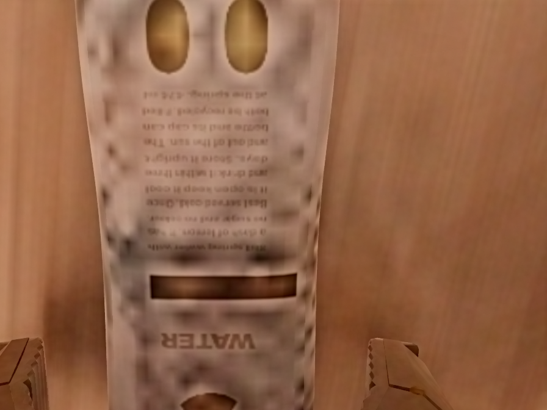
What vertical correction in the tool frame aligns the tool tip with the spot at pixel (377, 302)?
Up 0.013 m
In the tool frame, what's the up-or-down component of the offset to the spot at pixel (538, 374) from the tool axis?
Down 0.014 m
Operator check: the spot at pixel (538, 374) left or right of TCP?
Right
